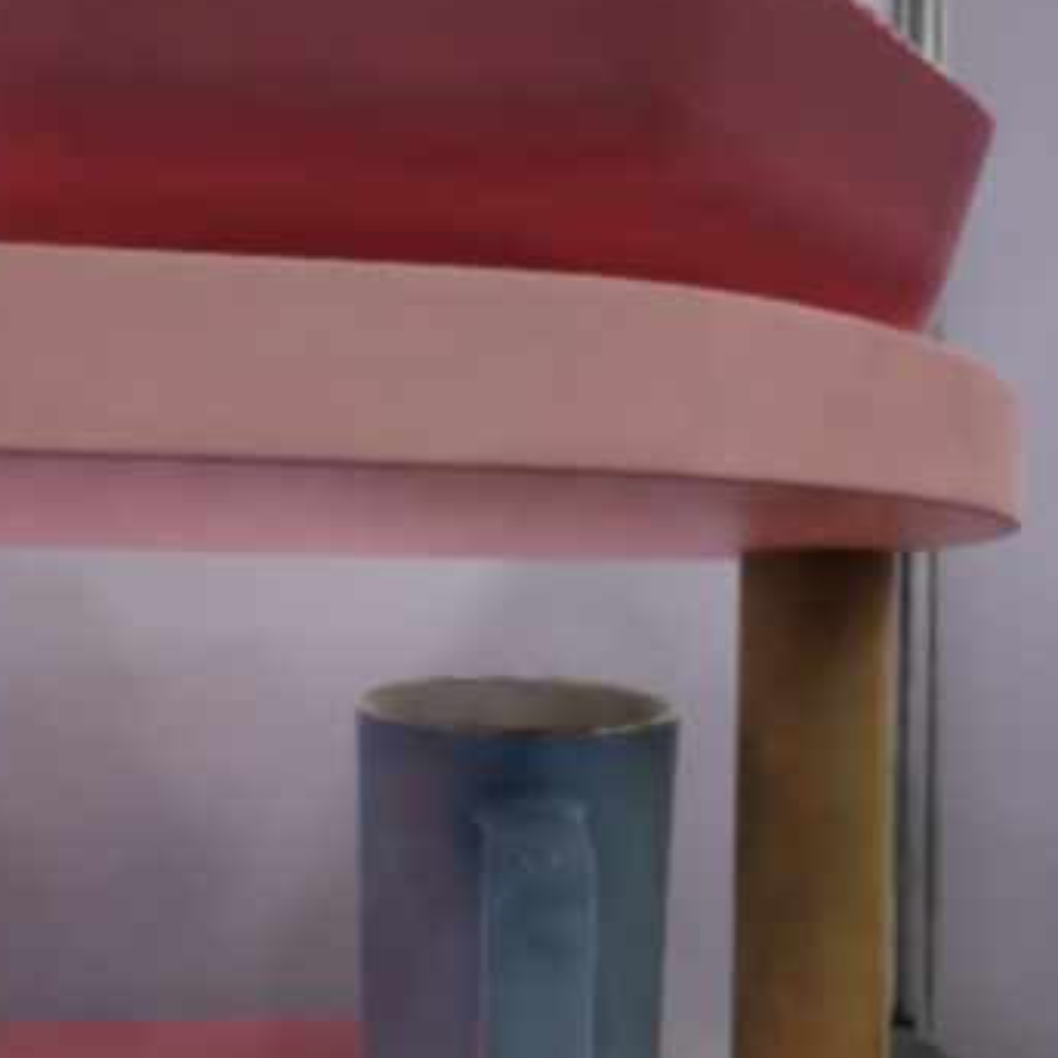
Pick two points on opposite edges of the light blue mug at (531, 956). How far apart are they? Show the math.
Actual span ≈ 7.1 cm
Edge pixels: (358, 956), (666, 956)
Span in the image = 666 − 358 = 308 px
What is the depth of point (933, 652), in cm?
55.8
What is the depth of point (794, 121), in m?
0.060
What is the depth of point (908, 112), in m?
0.068
